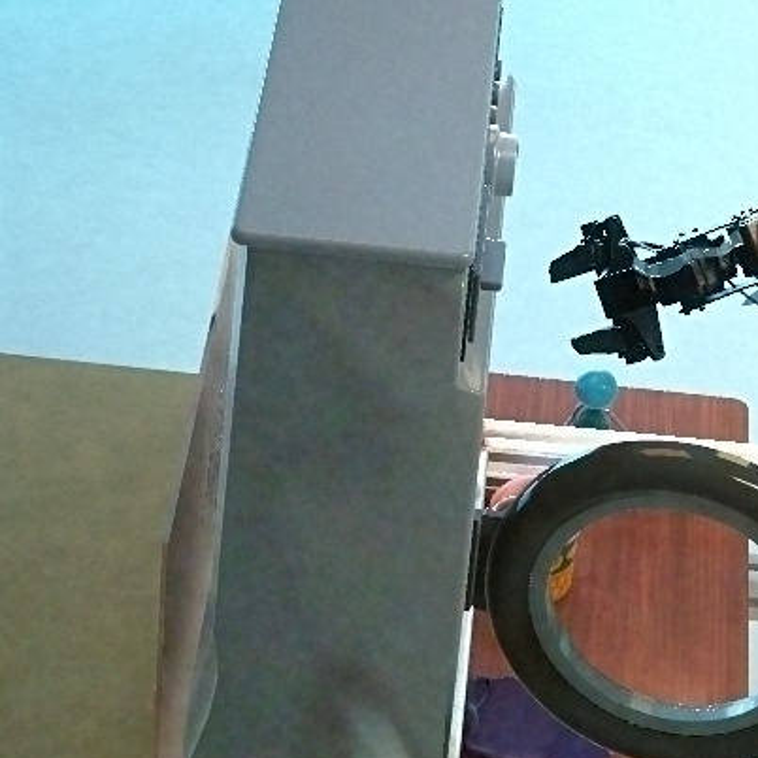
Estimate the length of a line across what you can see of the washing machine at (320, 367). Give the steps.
True size: about 15.4 cm
Edges: (230, 359), (488, 383)
Apparent size = sqrt((488 - 230)^2 + (383 - 359)^2) = 259 px
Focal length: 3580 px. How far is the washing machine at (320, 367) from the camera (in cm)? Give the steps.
Depth = focal length * true size / apparent size = 3580 * 15.4 / 259 = 212.9 cm
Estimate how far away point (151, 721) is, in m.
2.673
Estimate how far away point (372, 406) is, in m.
2.149
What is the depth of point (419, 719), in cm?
229.1
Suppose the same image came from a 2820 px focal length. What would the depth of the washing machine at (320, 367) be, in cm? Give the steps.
Depth = focal length * true size / apparent size = 2820 * 15.4 / 259 = 167.7 cm
